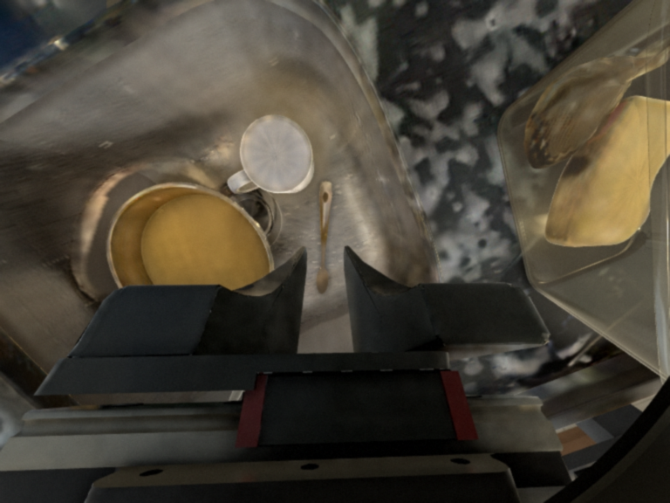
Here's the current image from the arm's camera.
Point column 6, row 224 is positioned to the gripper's left.
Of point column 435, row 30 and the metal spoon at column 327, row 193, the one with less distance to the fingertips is point column 435, row 30.
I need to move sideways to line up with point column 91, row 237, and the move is 0.33 m to the left.
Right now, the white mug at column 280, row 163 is 0.14 m from the gripper tips.
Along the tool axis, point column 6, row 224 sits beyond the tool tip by 0.06 m.
